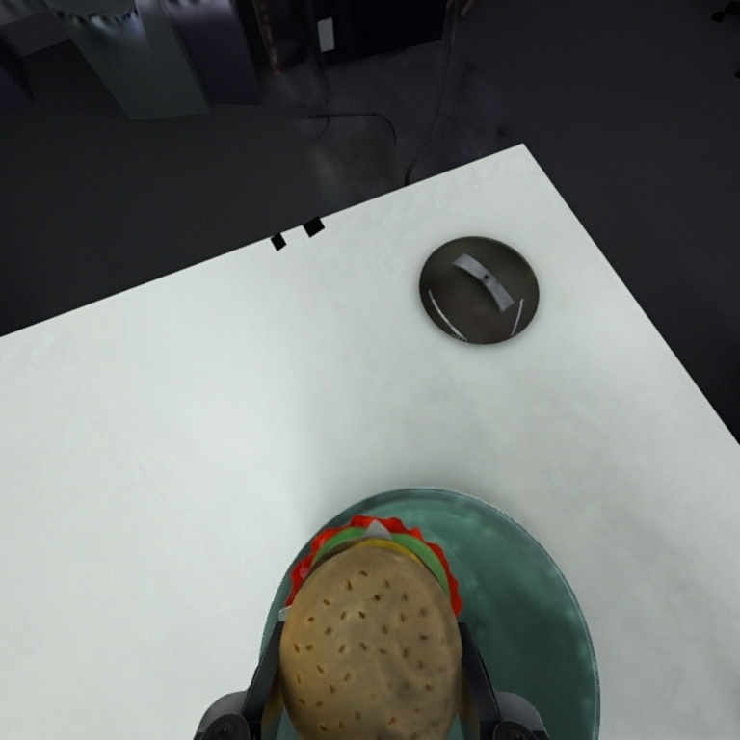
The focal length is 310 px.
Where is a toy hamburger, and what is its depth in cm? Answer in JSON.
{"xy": [383, 590], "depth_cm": 10.7}
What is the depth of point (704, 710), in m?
0.221
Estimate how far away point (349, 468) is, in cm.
26.1
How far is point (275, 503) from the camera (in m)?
0.254
